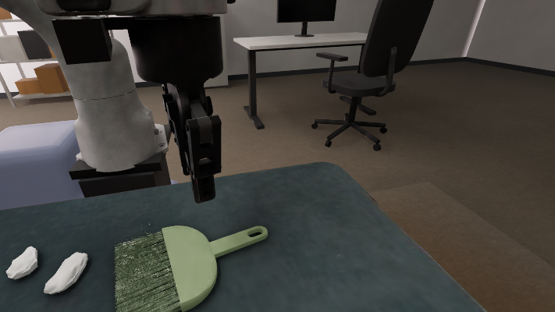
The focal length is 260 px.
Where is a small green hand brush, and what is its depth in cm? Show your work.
Position in the image: (182, 255)
Endpoints: (115, 294), (265, 227)
Apparent span = √((265 - 115)² + (294 - 227)²) = 164 px
True span ≈ 19.6 cm
Distance = focal length × true span / apparent span = 260 × 19.6 / 164 = 31.1 cm
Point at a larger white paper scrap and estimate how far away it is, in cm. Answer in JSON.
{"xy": [52, 287], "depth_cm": 29.8}
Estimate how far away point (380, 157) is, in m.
1.949
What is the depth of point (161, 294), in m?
0.285
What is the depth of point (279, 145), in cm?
215.1
